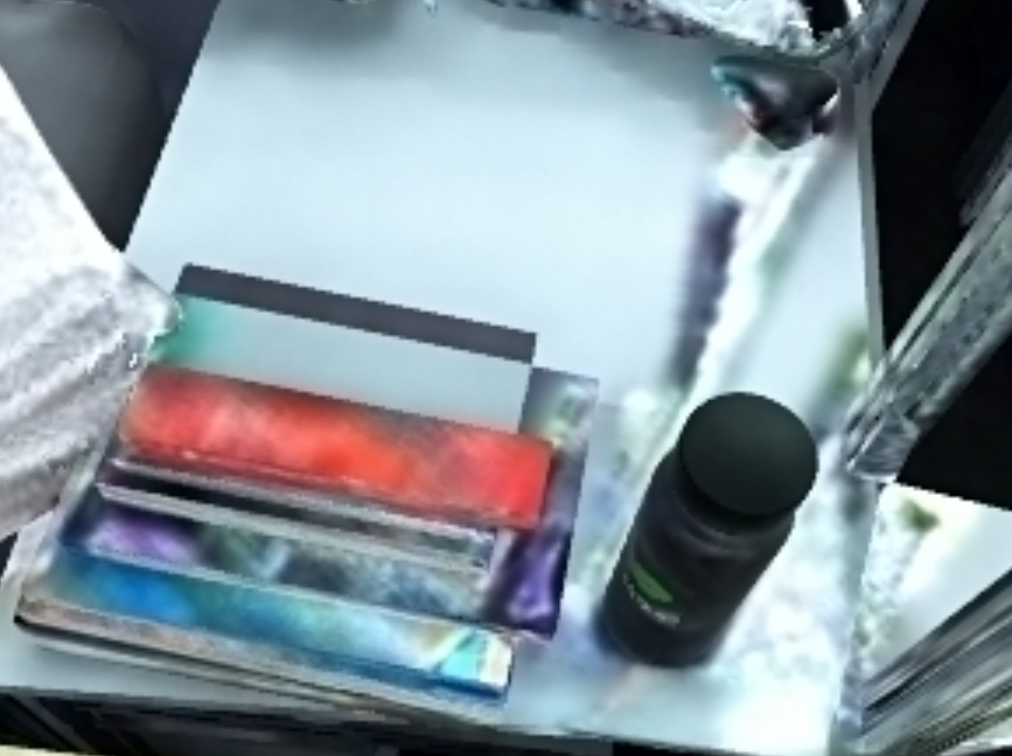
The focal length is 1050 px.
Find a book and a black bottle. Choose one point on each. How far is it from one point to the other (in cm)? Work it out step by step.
Book: at (103, 530), depth ≈ 57.3 cm
Black bottle: at (667, 614), depth ≈ 60.5 cm
Gap in the image plane ≈ 31.3 cm
Depth gap = 60.5 − 57.3 = 3.2 cm
Total distance = √(gap in the image plane² + depth gap²) = √(31.3² + 3.2²) = 31.5 cm
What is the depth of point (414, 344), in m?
0.60
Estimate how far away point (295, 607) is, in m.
0.58
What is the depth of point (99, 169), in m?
0.84
